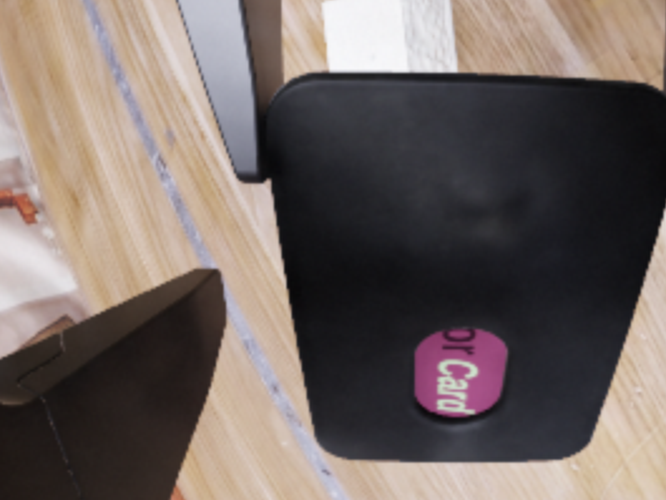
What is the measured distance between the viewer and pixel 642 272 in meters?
0.106

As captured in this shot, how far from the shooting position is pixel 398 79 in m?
0.090

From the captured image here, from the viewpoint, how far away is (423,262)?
0.361 ft

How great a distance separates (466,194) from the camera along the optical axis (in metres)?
0.100

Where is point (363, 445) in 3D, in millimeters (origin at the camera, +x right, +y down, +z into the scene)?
(6, 45, 148)

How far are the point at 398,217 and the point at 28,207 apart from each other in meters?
0.773

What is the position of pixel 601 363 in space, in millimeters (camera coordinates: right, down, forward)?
(53, 23, 122)

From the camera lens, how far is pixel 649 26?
28.9cm

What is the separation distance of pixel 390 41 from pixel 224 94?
0.844 feet

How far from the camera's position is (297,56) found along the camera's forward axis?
17.50 inches

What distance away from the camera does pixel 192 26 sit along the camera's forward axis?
8.9 cm

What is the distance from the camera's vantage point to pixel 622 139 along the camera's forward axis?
90mm
